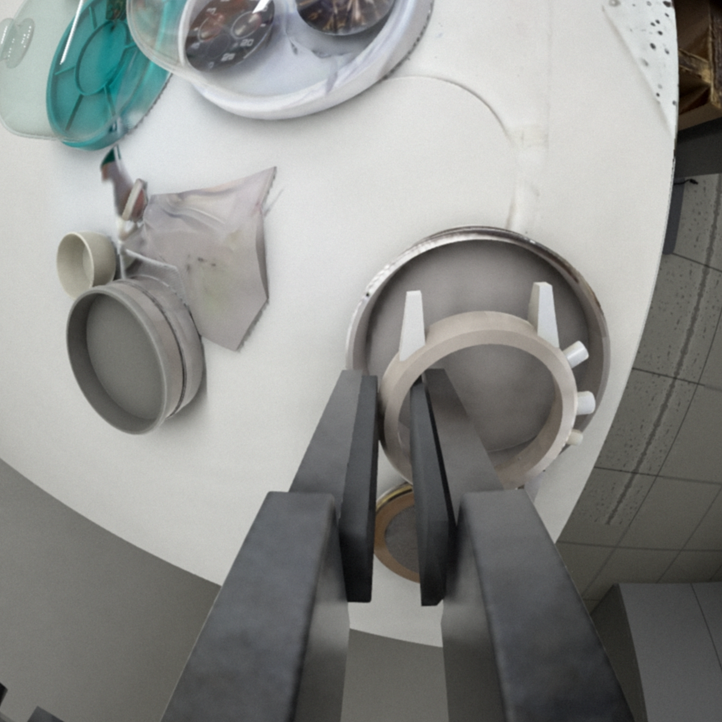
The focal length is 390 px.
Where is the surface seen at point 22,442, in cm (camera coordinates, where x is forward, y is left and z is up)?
(25.7, 31.0, -7.1)

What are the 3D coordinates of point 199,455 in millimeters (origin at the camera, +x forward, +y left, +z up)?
(187, 84, -49)

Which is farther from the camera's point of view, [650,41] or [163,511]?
[163,511]

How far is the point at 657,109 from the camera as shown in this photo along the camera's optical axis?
0.279 ft

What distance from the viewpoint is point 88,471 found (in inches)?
9.04

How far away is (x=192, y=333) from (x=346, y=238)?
76 mm

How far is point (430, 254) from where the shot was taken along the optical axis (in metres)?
0.10

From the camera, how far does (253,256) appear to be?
0.13 metres

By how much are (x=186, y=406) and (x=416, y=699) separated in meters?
1.74

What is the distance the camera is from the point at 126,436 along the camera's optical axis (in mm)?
200

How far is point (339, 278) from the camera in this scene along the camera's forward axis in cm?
13.6

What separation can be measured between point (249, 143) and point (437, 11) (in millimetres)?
83

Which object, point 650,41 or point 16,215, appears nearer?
point 650,41

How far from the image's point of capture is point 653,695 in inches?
27.91

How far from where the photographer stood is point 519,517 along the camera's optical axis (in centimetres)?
3.1
